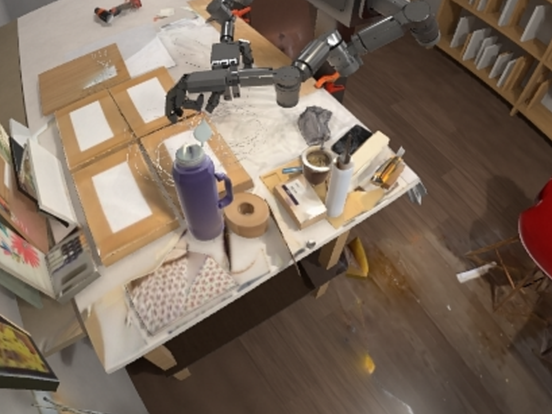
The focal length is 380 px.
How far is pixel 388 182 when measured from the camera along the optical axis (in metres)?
1.121

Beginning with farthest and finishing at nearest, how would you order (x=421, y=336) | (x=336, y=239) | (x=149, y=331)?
(x=421, y=336), (x=336, y=239), (x=149, y=331)

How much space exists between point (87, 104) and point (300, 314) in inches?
55.59

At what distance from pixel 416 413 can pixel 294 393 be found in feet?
2.059

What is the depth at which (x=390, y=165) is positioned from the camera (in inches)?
44.67

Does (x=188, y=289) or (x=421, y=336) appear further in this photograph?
(x=421, y=336)

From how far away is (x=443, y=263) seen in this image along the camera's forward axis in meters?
2.080

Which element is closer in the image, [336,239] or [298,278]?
[336,239]

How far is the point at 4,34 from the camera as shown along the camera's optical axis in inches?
67.46

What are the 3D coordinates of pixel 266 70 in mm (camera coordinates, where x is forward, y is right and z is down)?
(939, -27, -355)

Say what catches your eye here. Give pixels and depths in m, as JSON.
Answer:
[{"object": "grey rag", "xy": [308, 127], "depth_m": 1.239}, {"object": "floral fabric", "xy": [170, 282], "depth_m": 0.937}, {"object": "purple thermos", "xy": [207, 224], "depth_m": 0.948}]

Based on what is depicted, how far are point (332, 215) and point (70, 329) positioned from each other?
0.791m

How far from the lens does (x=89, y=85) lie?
53.59 inches

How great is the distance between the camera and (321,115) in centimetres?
129.5

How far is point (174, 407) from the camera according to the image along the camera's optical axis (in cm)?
160.5

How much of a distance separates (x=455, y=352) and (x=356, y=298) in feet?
2.085

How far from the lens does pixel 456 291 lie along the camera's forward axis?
6.489 ft

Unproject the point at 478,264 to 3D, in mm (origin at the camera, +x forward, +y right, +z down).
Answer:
(2076, 1245, 362)
